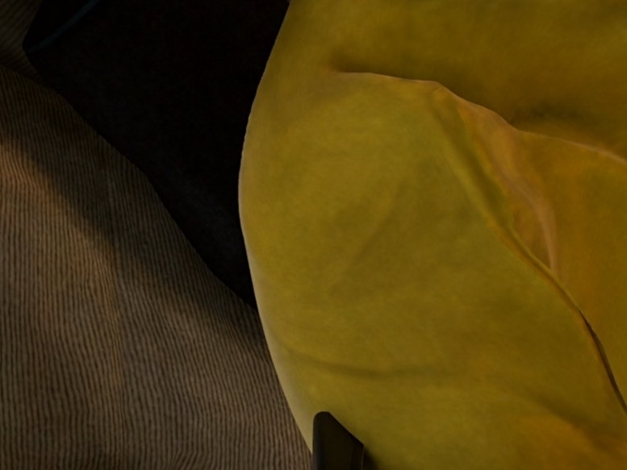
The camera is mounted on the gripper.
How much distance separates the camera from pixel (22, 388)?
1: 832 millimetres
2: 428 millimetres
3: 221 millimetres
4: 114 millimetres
2
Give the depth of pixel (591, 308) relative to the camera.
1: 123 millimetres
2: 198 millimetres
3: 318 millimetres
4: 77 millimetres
2
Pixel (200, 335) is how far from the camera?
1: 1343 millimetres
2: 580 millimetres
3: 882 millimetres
2
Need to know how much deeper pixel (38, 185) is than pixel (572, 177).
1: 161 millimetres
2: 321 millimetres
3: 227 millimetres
2
